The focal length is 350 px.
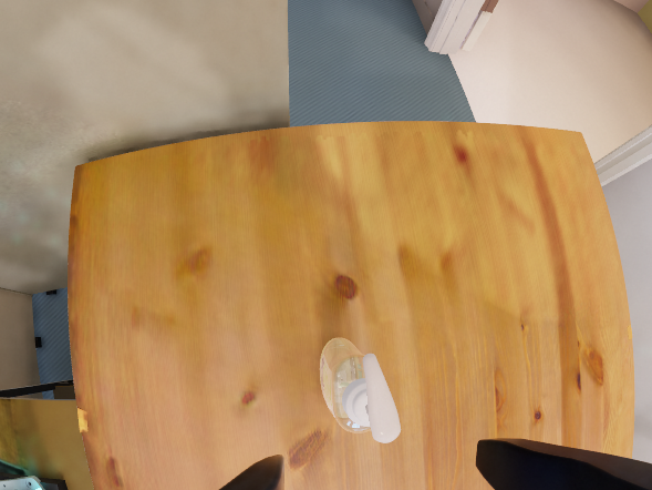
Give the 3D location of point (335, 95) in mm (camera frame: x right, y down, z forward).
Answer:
(43, -577, 1279)

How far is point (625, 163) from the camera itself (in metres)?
0.569

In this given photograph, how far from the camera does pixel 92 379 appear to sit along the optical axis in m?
0.302

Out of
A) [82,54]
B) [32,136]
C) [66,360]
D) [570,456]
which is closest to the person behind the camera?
[570,456]

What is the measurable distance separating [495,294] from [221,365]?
12.02 inches

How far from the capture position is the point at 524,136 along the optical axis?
0.425 metres

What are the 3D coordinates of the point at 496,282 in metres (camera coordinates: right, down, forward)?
(0.195, 0.040, 0.368)

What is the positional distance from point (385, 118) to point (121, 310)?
118.5 cm

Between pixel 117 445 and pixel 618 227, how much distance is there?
1018 millimetres

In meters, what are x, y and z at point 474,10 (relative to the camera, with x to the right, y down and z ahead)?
(0.613, -0.959, 1.128)

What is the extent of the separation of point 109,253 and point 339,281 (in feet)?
0.840

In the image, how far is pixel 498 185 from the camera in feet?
1.310

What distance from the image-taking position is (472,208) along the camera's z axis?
15.24 inches

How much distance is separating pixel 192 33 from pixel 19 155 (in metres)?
0.293

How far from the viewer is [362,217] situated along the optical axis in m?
0.372

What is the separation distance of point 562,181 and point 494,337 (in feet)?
0.824

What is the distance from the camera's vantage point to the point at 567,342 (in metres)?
0.358

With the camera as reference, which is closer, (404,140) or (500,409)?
(500,409)

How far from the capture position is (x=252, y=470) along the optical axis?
9.5 centimetres

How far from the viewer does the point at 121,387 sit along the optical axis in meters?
0.304

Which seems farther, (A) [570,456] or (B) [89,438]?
(B) [89,438]

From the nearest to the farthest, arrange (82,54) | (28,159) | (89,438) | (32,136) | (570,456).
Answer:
(570,456) → (82,54) → (89,438) → (32,136) → (28,159)

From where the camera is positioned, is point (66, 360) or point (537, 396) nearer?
point (537, 396)
